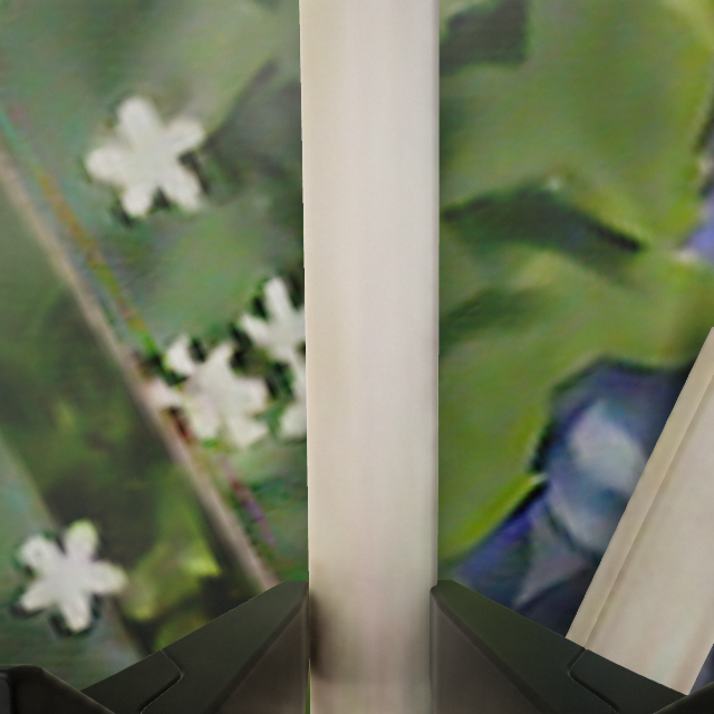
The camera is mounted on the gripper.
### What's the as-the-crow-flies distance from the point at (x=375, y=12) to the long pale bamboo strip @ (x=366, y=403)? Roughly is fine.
roughly 5 cm

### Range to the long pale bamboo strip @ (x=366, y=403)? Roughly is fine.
Roughly 9 cm.

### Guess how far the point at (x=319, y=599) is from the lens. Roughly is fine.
Depth: 9 cm.

